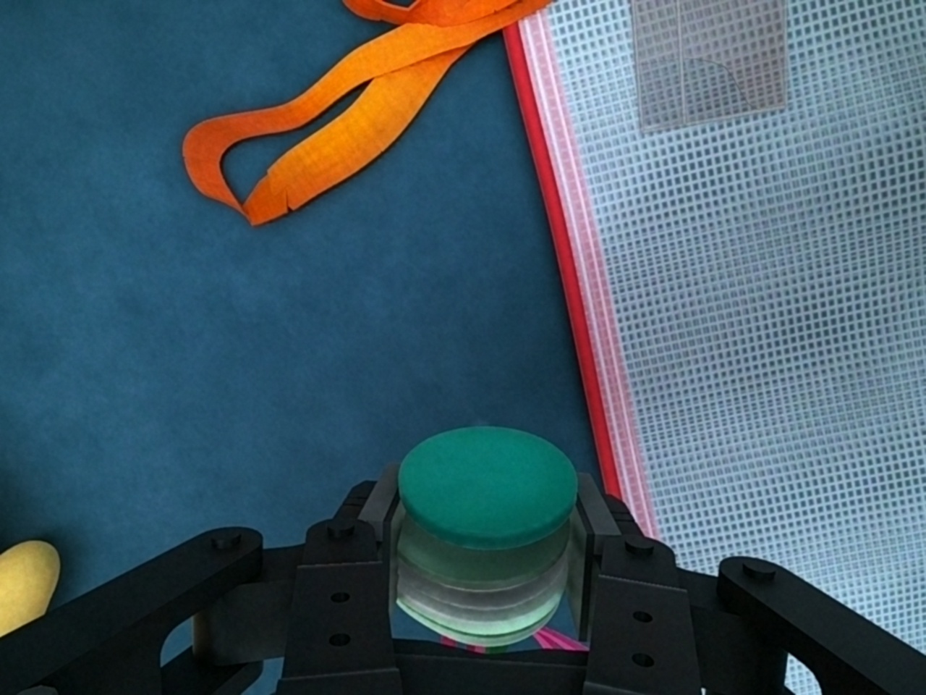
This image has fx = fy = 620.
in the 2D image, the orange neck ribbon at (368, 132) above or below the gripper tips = above
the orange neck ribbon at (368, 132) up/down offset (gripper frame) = up 0.103 m
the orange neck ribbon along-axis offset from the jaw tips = 0.074 m
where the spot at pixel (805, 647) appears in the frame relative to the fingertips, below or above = below
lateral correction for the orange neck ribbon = left
